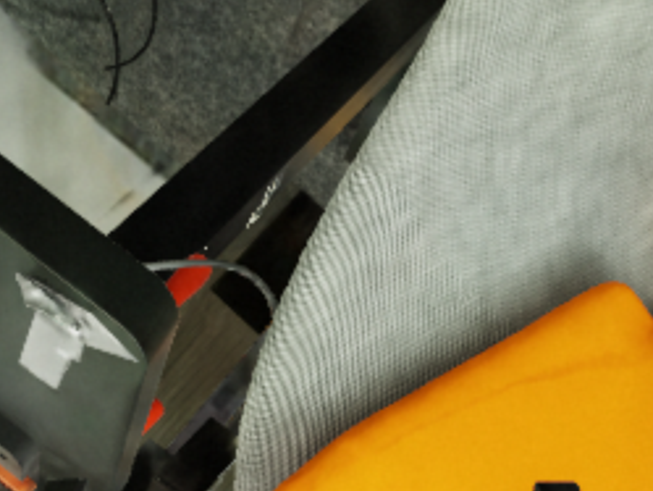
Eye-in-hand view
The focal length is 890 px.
**Question:** Measure how far the surface at column 389, row 403 and the desk at column 66, row 334 are from each other. Reply in plain English.
**Answer:** The surface at column 389, row 403 and the desk at column 66, row 334 sit about 13.4 centimetres from each other.

**Question:** Estimate the camera's range to the desk at column 66, row 334. Reply in plain English.
**Answer:** Seen from the camera, the desk at column 66, row 334 lies at a depth of 33.3 centimetres.

**Question:** Given the surface at column 536, row 353 and the surface at column 216, row 421, return the one closer to the camera. Reply in plain English.
**Answer:** Of the surface at column 216, row 421 and the surface at column 536, row 353, the one nearer the lens is the surface at column 536, row 353.

**Question:** How do the surface at column 292, row 40 and the surface at column 363, row 363 compare, which is closer to the camera? Reply in plain English.
**Answer:** Of the surface at column 292, row 40 and the surface at column 363, row 363, the lower depth value goes to the surface at column 363, row 363.

**Question:** Is the surface at column 389, row 403 nearer the camera than the surface at column 77, row 287, or is it the reverse? Reply in plain English.
**Answer:** Of the surface at column 389, row 403 and the surface at column 77, row 287, nearest the camera position is the surface at column 77, row 287.

**Question:** How much distance separates the camera from the surface at column 423, row 447? Reply in plain English.
**Answer:** The distance between the lens and the surface at column 423, row 447 is 35.2 centimetres.

